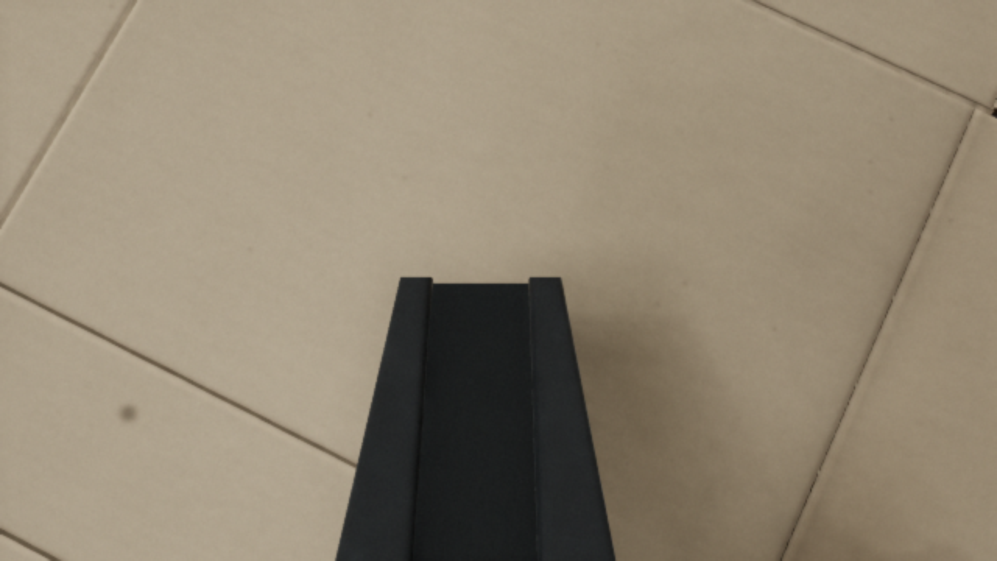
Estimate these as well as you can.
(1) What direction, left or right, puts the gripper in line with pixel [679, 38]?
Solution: right
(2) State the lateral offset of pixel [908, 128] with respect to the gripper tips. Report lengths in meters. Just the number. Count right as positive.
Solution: 0.088
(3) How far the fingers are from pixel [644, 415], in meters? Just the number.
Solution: 0.059
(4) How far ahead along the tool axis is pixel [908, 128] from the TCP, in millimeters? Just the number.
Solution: 69
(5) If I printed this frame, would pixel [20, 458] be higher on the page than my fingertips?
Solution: no
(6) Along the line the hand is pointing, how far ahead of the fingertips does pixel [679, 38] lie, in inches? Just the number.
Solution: 3.4
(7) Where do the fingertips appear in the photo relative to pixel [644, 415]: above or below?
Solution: above
